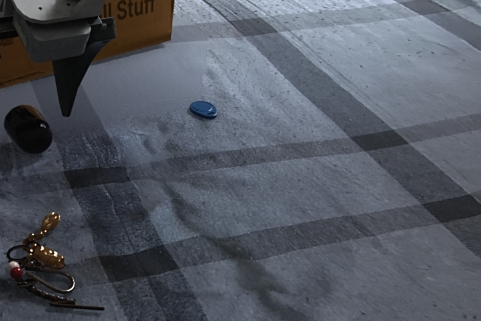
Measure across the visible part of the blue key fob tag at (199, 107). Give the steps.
Physical size ≈ 3.2 cm
Opposite edges: (190, 105), (217, 113)
Apparent size = √((217 - 190)² + (113 - 105)²) = 28 px
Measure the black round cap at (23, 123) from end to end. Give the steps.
Physical size ≈ 5.0 cm
Opposite edges: (12, 108), (44, 151)
Apparent size = √((44 - 12)² + (151 - 108)²) = 54 px
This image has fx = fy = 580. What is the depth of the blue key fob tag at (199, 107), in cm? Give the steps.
Depth = focal length × physical size / apparent size = 580 × 3.2 / 28 = 66.3 cm
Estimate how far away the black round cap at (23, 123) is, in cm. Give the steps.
Depth = focal length × physical size / apparent size = 580 × 5.0 / 54 = 53.7 cm
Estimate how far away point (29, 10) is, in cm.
37.9
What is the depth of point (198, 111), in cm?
63.2
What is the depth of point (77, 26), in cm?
39.5
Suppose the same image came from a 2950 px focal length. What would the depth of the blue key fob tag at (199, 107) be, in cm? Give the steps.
Depth = focal length × physical size / apparent size = 2950 × 3.2 / 28 = 337.1 cm
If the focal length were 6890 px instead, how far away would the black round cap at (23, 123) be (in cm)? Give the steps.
Depth = focal length × physical size / apparent size = 6890 × 5.0 / 54 = 638.0 cm
